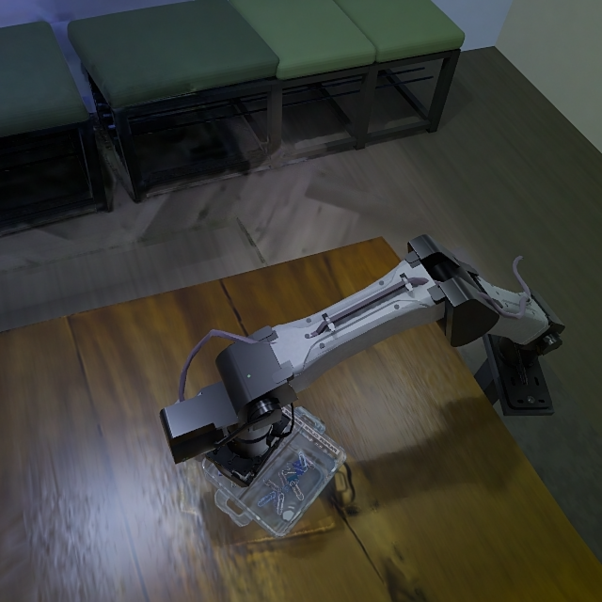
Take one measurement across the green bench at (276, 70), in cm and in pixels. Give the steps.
True size ≈ 139.1 cm
Edges: (97, 112), (458, 28)
Size in pixels = sqrt((458 - 97)^2 + (112 - 28)^2) = 371 px
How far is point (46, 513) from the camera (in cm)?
76.0
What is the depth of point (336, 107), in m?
2.438
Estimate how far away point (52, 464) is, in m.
0.797
